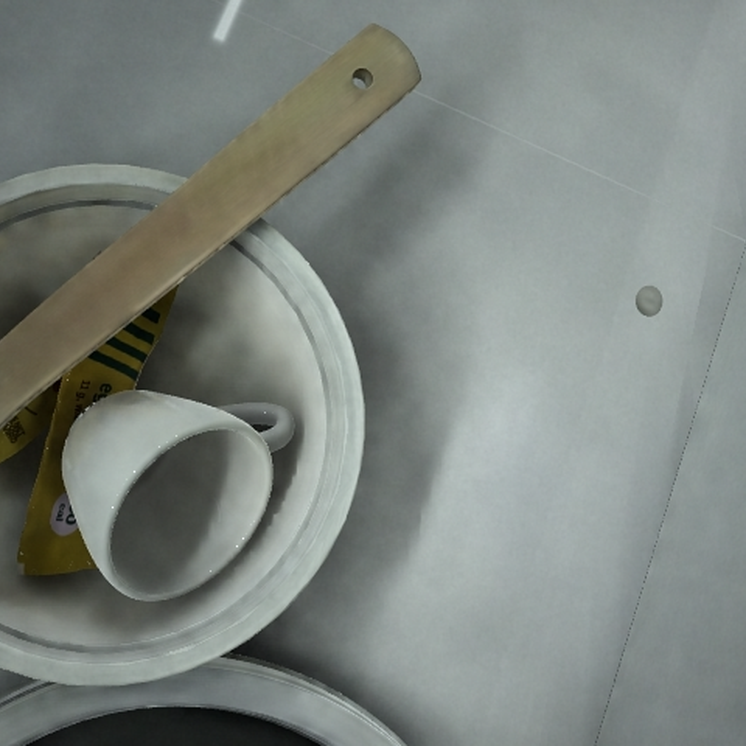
To fit around the white cup at column 151, row 530, the fingers should spread 0.06 m.
By my estimate, the white cup at column 151, row 530 is 0.35 m from the camera.
